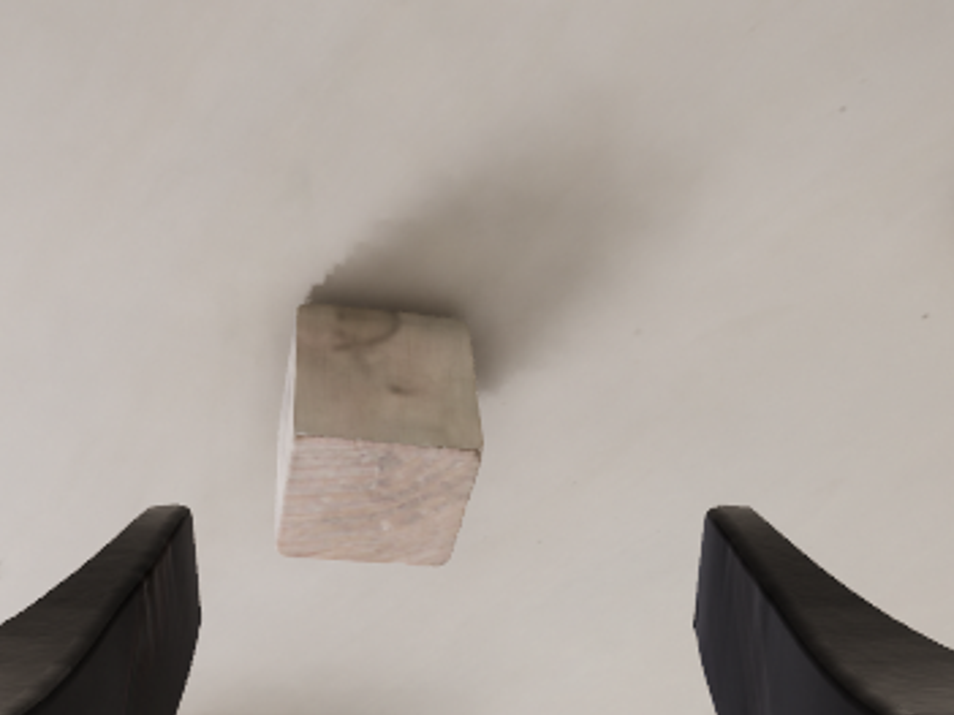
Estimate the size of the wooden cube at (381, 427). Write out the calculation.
Real size ≈ 5.4 cm
Edge pixels: (369, 562), (392, 313)
Apparent size = √((392 - 369)² + (562 - 313)²) = 250 px
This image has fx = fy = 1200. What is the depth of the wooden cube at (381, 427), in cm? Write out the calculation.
Depth = focal length · real size / apparent size = 1200 · 5.4 / 250 = 25.9 cm
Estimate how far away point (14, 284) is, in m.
0.256
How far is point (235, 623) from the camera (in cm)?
33.9
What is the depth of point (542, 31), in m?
0.226
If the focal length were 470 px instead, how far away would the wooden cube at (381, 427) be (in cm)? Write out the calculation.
Depth = focal length · real size / apparent size = 470 · 5.4 / 250 = 10.2 cm
